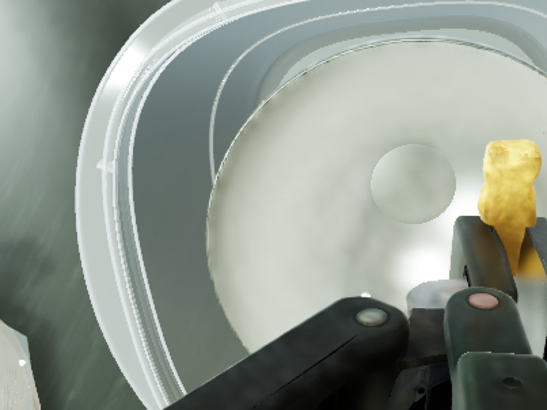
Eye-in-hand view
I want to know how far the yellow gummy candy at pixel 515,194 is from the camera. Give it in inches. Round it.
6 in
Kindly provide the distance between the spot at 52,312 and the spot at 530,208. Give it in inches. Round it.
9 in
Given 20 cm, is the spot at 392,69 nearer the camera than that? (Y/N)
N
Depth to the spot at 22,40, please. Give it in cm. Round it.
28 cm
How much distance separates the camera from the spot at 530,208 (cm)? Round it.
15 cm
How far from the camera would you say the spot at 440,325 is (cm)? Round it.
13 cm
